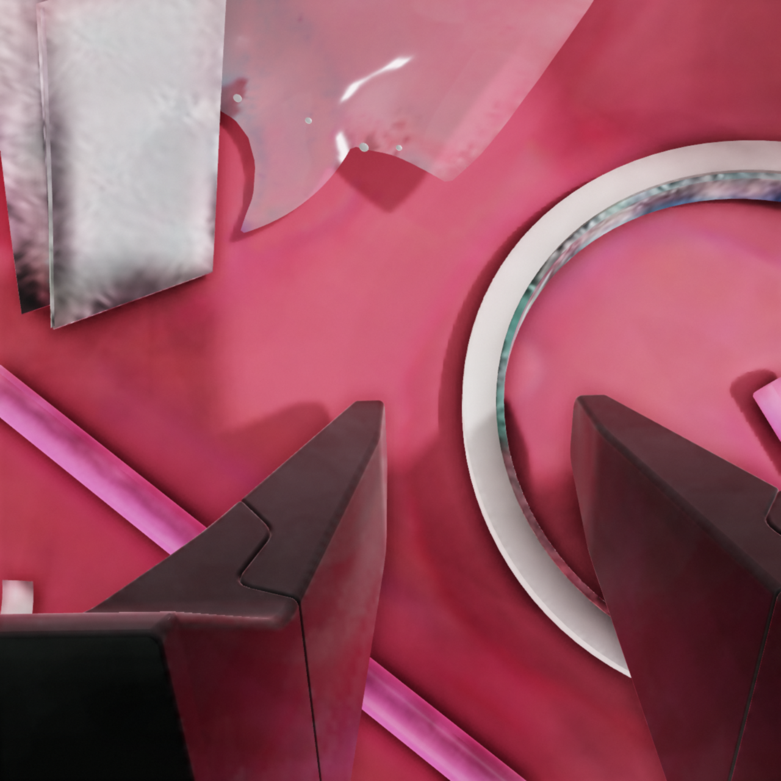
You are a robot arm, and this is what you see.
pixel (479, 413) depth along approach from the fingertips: 1.0 cm
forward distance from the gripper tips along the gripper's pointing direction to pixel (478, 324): 2.0 cm
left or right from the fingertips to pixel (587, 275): right
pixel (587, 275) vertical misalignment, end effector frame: up 1.3 cm
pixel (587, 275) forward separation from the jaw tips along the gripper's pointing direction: 3.2 cm
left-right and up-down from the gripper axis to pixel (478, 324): right 0.1 cm / up 0.8 cm
